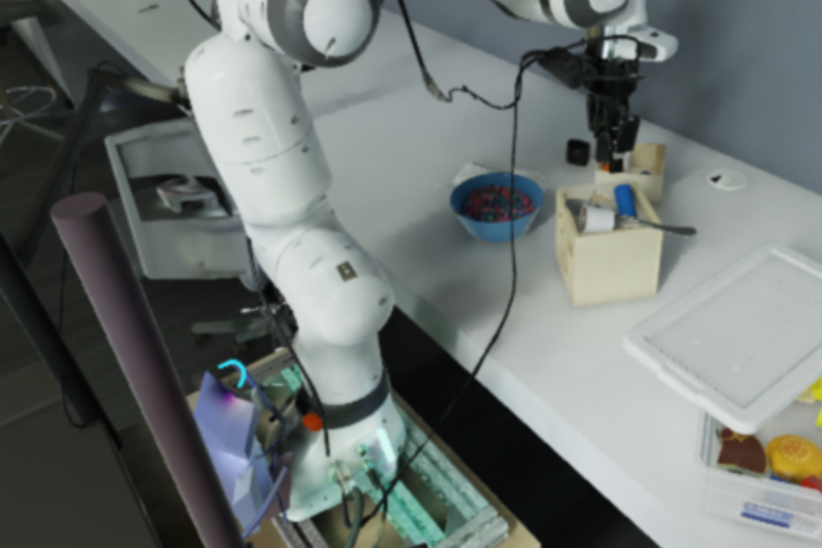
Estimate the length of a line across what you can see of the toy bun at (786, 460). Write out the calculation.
Actual span ~ 6.8 cm
Edge pixels: (769, 466), (819, 450)
Span in pixels = sqrt((819 - 769)**2 + (466 - 450)**2) = 52 px
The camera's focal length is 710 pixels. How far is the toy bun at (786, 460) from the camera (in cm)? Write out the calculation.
Distance from the camera = focal length * actual span / span in pixels = 710 * 6.8 / 52 = 92.8 cm
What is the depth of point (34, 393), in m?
1.087
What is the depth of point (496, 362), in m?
1.076
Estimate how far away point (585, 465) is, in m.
0.986
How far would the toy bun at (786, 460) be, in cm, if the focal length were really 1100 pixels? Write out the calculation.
Distance from the camera = focal length * actual span / span in pixels = 1100 * 6.8 / 52 = 143.8 cm
